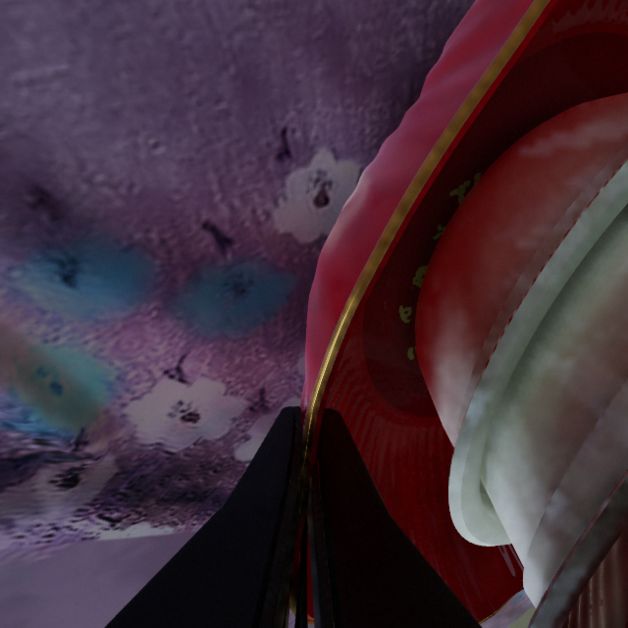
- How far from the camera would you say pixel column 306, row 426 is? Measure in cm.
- 6.5 centimeters.
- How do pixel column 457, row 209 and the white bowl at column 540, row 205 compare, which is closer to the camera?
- The white bowl at column 540, row 205.
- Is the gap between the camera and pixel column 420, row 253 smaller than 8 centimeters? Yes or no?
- No.
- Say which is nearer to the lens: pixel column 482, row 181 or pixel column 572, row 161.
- Pixel column 572, row 161.
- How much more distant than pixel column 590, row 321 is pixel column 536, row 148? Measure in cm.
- 2.8 centimeters.
